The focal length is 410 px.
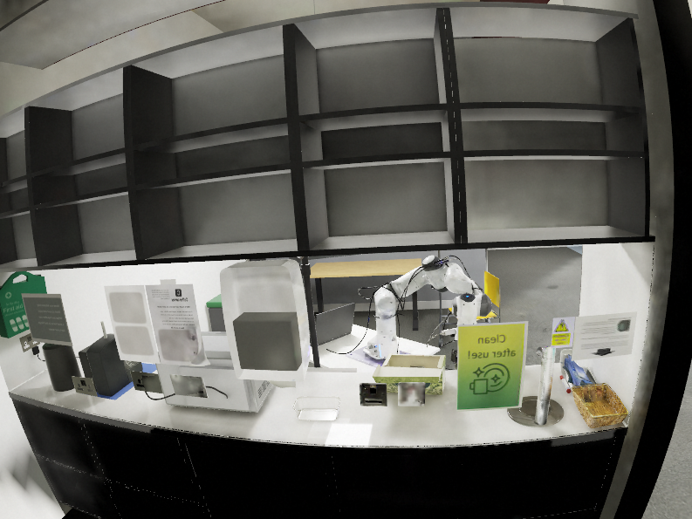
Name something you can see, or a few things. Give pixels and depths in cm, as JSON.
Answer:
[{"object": "clear food box", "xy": [320, 412], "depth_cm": 145.1}, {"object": "towel dispenser", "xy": [247, 304], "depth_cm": 138.6}, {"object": "brown wicker basket", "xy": [593, 408], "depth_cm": 127.4}]

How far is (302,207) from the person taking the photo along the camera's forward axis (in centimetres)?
115.8

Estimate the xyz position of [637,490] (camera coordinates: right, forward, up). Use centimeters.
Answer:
(105.1, 105.3, -84.5)

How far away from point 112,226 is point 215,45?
928 millimetres

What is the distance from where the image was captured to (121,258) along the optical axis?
1.364m

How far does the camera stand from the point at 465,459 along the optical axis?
1235 millimetres

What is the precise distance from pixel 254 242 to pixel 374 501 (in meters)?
1.066

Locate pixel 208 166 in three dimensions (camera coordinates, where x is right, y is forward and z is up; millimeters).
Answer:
(-520, 1468, 353)

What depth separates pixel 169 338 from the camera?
1331mm

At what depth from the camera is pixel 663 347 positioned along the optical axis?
952 mm

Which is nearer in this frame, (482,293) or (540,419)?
(540,419)

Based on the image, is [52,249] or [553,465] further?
[52,249]

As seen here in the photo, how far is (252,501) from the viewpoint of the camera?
143.3 cm

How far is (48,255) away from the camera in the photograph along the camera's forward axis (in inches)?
56.30

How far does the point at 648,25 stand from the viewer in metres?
0.824

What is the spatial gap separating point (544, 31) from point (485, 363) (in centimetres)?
110.4

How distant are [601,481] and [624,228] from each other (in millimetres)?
950

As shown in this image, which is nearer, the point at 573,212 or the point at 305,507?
the point at 573,212
